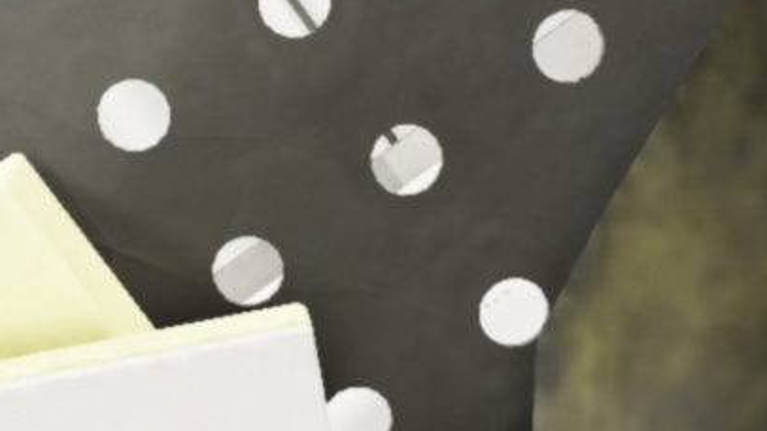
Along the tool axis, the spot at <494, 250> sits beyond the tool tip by 12 mm.
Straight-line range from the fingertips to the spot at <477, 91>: 36 mm.
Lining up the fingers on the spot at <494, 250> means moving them 28 mm right and 9 mm up.
